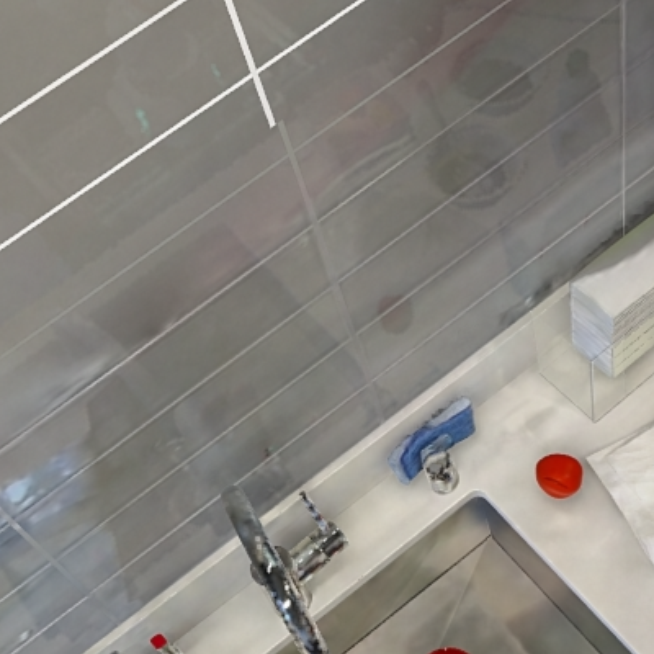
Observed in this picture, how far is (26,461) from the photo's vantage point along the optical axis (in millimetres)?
1147

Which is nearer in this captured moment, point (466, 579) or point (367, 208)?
point (367, 208)

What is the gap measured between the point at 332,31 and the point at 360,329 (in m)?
0.405

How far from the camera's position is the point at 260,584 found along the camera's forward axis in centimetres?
142.5

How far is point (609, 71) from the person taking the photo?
1324 millimetres

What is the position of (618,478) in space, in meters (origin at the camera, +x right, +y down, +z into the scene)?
(0.371, 0.192, 1.518)

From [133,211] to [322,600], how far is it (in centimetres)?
68.0

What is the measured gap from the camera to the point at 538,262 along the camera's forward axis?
149.7cm

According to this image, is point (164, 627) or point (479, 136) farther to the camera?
point (164, 627)

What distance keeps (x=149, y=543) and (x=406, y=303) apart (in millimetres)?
400

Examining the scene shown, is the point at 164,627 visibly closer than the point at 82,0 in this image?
No

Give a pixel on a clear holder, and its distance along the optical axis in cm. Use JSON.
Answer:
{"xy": [555, 326], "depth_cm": 157.1}

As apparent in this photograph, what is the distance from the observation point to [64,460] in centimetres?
118.0

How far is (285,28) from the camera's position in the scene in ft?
3.283

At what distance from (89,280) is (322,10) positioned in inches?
11.88

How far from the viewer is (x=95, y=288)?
41.62 inches

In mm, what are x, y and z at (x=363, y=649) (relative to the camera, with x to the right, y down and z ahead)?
(51, 445, 1643)

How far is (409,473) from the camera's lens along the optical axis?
5.125 ft
